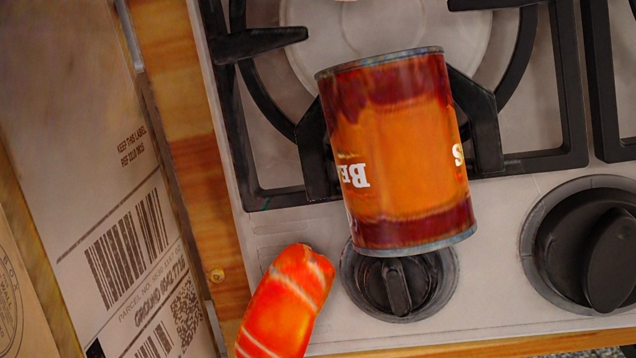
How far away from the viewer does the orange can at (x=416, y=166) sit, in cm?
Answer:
The orange can at (x=416, y=166) sits about 19.5cm away.
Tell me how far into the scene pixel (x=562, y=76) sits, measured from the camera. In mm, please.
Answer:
I'd say 228mm.
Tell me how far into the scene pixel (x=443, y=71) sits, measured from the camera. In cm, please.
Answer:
Estimated at 20.2cm.
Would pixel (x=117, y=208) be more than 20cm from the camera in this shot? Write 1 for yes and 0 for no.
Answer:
1
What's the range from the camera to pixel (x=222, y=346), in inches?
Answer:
Roughly 12.9in from the viewpoint.
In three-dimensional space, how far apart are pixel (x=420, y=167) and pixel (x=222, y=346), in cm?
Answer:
I'd say 18.3cm.
